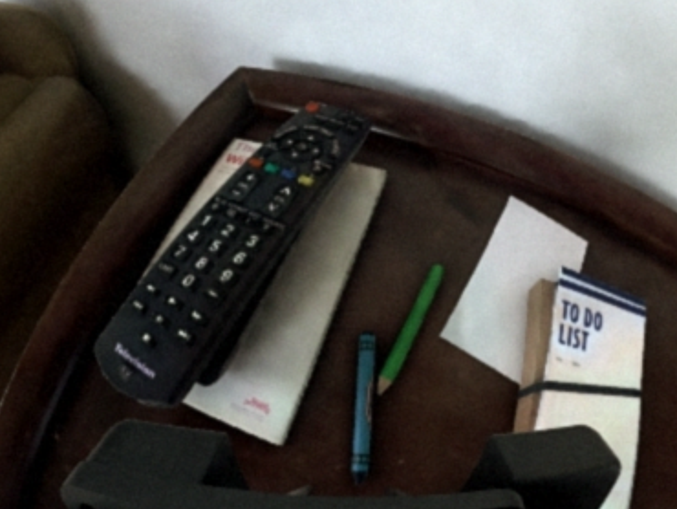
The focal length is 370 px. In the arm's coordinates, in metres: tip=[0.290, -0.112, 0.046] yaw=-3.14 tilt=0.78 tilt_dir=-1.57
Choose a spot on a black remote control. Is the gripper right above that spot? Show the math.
Black remote control: at (240, 246)
Going straight down, the gripper lands at: (347, 488)
Gap right in the picture ≈ -0.054 m
Gap up in the picture ≈ 0.108 m
Picture right, in the arm's axes = (cos(yaw), sin(yaw)) = (cos(-3.14), sin(-3.14)) = (-1.000, -0.002)
Picture up, in the arm's axes = (-sin(yaw), cos(yaw)) = (0.002, -1.000)
Move = gap right × picture right + gap up × picture up = -0.054 × (-1.000, -0.002) + 0.108 × (0.002, -1.000) = (0.054, -0.108) m
Goal = tip + move = (0.290, -0.112) + (0.054, -0.108) = (0.344, -0.220) m
Distance to move = √(0.054² + (-0.108)²) = 0.121 m
Lined up (within 0.02 m)? 0.121 ≥ 0.02, so no
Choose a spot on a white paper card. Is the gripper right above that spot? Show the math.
White paper card: at (491, 317)
Going straight down, the gripper lands at: (347, 488)
Gap right in the picture ≈ 0.084 m
Gap up in the picture ≈ 0.095 m
Picture right, in the arm's axes = (cos(yaw), sin(yaw)) = (cos(-3.14), sin(-3.14)) = (-1.000, -0.002)
Picture up, in the arm's axes = (-sin(yaw), cos(yaw)) = (0.002, -1.000)
Move = gap right × picture right + gap up × picture up = 0.084 × (-1.000, -0.002) + 0.095 × (0.002, -1.000) = (-0.084, -0.095) m
Goal = tip + move = (0.290, -0.112) + (-0.084, -0.095) = (0.206, -0.207) m
Distance to move = √((-0.084)² + (-0.095)²) = 0.127 m
Lined up (within 0.02 m)? 0.127 ≥ 0.02, so no
